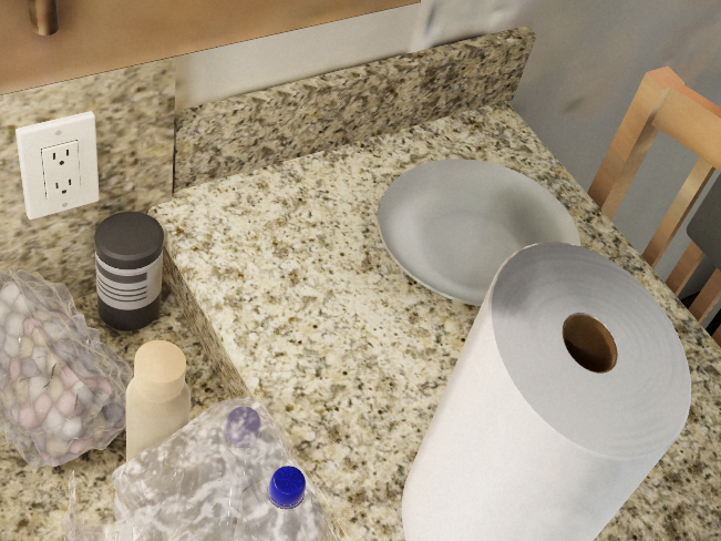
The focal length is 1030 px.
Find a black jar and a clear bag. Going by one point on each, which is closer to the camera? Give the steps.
Black jar: at (131, 285), depth ≈ 105.7 cm
Clear bag: at (39, 396), depth ≈ 93.5 cm
Compare the depths: 93.5 < 105.7
Closer to the camera: clear bag
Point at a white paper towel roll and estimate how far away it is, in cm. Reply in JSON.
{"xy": [550, 363], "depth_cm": 69.3}
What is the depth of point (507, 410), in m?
0.689
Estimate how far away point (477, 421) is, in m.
0.731
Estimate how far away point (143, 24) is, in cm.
50.6
